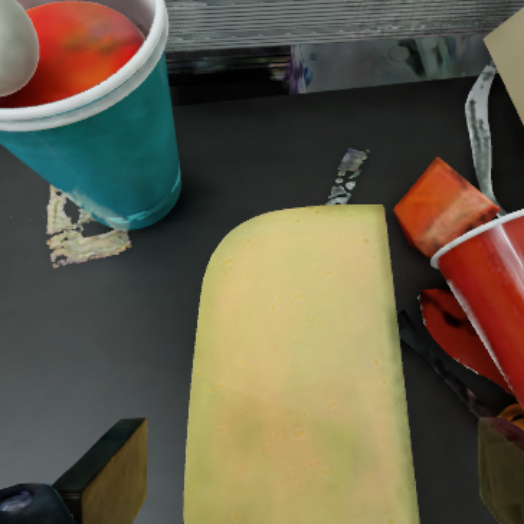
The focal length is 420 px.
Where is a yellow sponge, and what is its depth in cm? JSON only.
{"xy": [334, 399], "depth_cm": 14.4}
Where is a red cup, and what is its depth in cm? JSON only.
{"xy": [518, 264], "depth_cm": 18.2}
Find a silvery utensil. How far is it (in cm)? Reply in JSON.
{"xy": [474, 101], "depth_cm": 29.5}
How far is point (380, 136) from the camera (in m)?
0.288
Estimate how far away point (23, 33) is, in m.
0.144
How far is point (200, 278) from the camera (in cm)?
24.6
